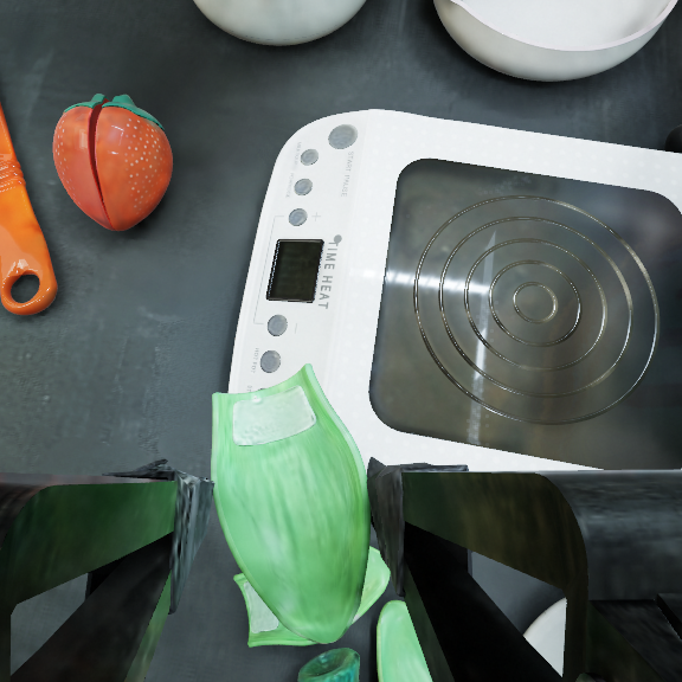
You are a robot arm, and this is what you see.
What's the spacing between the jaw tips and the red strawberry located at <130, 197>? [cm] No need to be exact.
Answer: 15 centimetres.
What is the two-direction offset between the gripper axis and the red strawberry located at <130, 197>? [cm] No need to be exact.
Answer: 7 centimetres to the left, 8 centimetres up.
